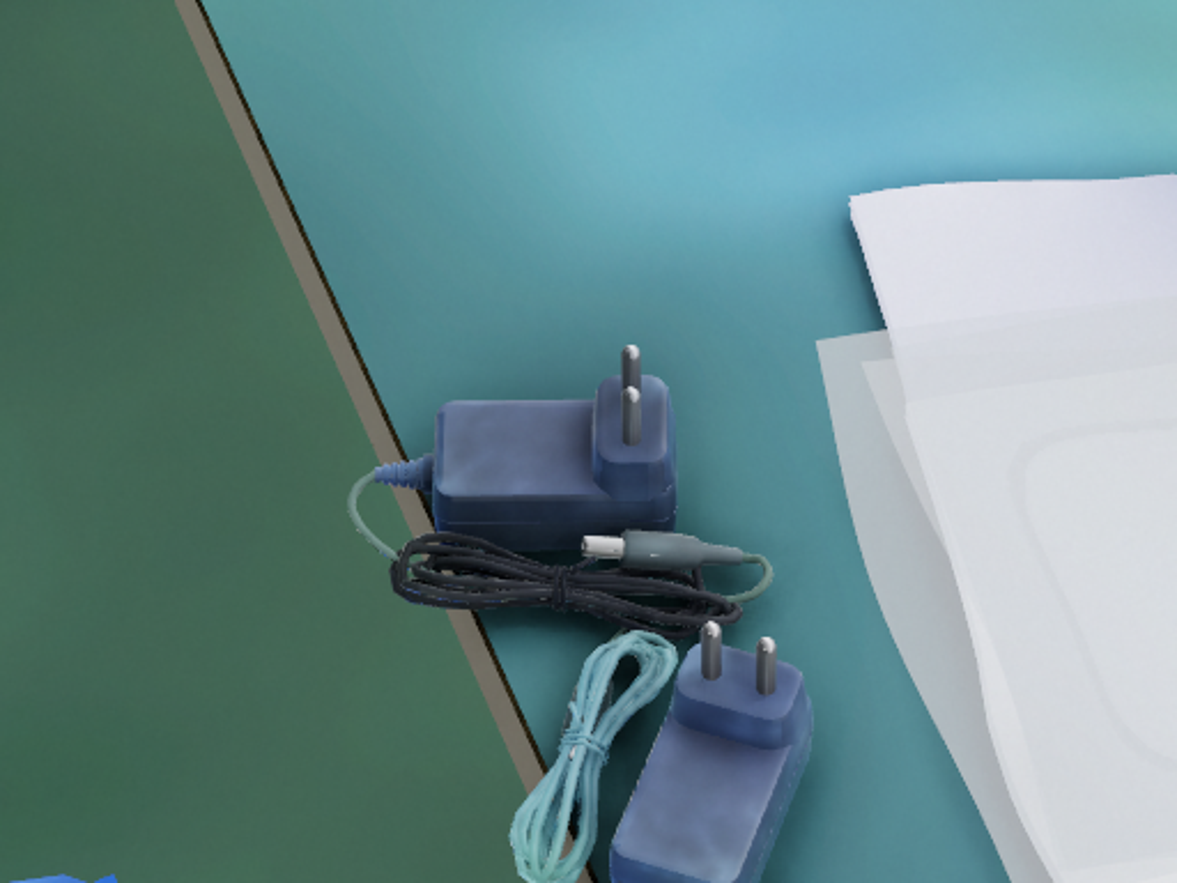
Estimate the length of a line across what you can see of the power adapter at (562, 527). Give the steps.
Real size ≈ 7.3 cm
Edge pixels: (428, 606), (677, 462)
Size in pixels = √((677 - 428)² + (606 - 462)²) = 288 px
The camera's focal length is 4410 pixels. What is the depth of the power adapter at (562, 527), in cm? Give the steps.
Distance from the camera = focal length · real size / size in pixels = 4410 · 7.3 / 288 = 111.8 cm
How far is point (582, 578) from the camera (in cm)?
112.0
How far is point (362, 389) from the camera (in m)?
1.194
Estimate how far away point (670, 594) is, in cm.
111.7
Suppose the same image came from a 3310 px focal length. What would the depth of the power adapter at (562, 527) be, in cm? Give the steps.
Distance from the camera = focal length · real size / size in pixels = 3310 · 7.3 / 288 = 83.9 cm
